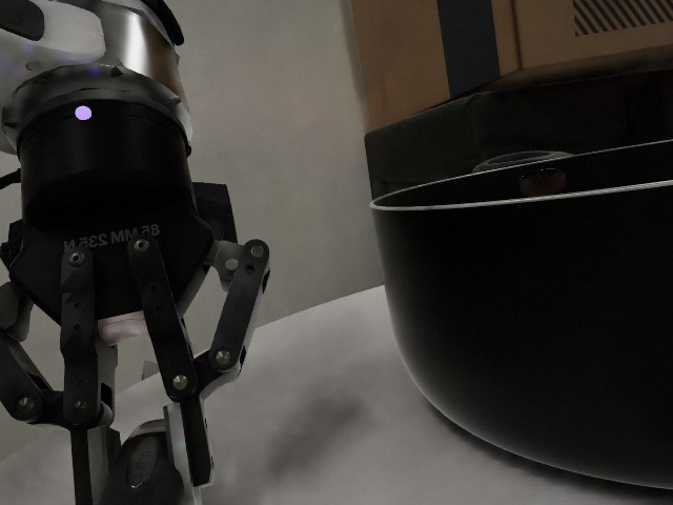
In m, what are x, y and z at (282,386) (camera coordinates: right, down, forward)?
(-0.034, 0.085, 0.323)

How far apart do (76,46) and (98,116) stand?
31 millimetres

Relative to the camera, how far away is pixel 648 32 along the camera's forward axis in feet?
2.01

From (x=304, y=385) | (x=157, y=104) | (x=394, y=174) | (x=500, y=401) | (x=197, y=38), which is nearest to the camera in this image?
(x=500, y=401)

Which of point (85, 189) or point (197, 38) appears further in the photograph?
point (197, 38)

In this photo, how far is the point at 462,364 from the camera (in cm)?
19.4

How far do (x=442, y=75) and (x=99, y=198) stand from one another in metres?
0.68

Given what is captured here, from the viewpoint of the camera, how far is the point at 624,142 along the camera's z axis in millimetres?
730

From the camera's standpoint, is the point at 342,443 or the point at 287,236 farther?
the point at 287,236

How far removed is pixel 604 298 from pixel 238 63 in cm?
124.7

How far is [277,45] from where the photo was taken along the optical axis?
4.164 ft

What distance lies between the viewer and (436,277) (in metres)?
0.19

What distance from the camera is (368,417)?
264 millimetres

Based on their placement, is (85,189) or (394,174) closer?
(85,189)

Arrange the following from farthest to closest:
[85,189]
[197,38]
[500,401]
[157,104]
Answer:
[197,38] → [157,104] → [85,189] → [500,401]

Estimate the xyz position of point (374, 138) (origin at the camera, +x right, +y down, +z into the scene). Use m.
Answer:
(0.081, -0.242, 1.085)

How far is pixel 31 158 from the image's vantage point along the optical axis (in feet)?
0.70

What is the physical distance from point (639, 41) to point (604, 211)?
1.953 feet

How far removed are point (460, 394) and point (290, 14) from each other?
1.26 m

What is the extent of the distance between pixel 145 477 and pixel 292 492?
6.7cm

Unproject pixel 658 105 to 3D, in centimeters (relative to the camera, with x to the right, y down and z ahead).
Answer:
(45.6, -20.8, 73.2)

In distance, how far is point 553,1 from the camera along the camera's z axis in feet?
1.93

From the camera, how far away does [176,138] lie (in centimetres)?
24.0
